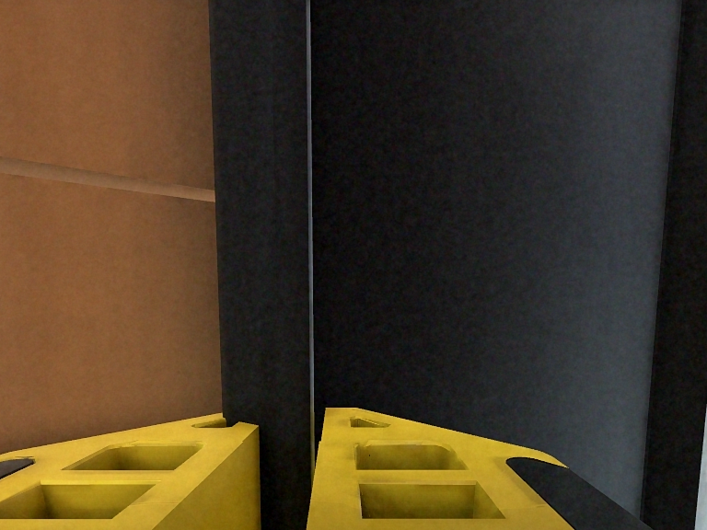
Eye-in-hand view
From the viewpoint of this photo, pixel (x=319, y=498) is 1.6 in away.
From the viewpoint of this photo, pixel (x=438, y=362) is 4.6 in away.
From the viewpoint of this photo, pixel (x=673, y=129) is 8.5 in away.
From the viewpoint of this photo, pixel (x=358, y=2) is 3.5 in away.
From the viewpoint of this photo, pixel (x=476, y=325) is 5.0 in away.
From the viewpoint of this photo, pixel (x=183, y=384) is 3.6 in away.
